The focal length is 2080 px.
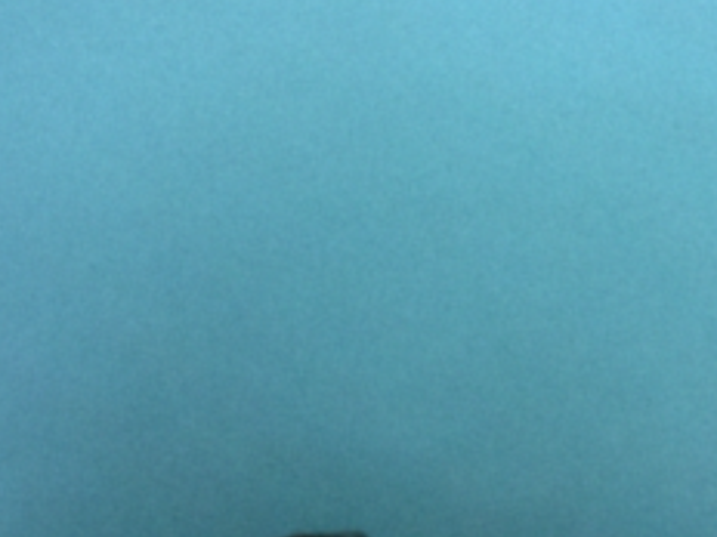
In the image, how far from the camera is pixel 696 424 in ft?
0.367

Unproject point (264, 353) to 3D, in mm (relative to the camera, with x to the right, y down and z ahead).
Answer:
(-5, 5, 118)

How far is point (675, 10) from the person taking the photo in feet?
0.429

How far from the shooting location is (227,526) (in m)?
0.111

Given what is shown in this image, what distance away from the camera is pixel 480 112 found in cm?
12.7

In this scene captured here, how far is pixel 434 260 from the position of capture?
121 millimetres

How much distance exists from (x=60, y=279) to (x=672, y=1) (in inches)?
1.66

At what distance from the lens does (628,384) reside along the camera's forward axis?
4.48 inches

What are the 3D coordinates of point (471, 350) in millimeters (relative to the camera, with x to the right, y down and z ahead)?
(6, 5, 116)

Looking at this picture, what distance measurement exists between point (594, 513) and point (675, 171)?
2.5cm

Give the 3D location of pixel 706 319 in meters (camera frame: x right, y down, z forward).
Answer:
(0.020, 0.003, 0.117)

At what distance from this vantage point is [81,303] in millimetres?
122

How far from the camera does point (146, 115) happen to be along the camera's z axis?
0.427 ft

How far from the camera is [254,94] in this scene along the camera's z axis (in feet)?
0.426

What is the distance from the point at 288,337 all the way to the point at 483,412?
0.013 meters

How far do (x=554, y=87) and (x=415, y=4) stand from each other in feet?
0.037

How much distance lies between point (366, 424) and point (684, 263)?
0.021m
